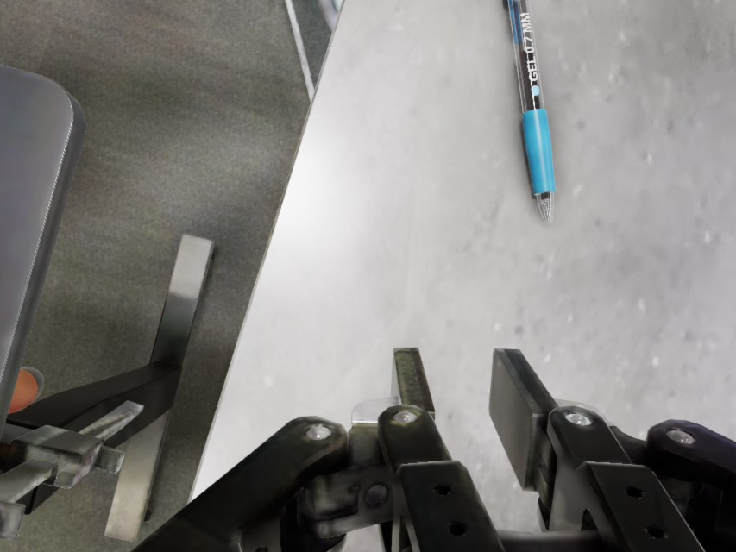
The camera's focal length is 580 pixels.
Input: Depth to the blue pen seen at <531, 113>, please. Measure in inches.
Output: about 11.0in
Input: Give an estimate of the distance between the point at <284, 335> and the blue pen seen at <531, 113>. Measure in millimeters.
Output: about 158mm
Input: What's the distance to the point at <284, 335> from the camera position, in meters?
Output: about 0.272m
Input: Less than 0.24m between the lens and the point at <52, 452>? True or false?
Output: false
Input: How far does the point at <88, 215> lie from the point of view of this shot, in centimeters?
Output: about 120.3cm
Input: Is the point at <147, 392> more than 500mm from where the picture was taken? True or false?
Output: true
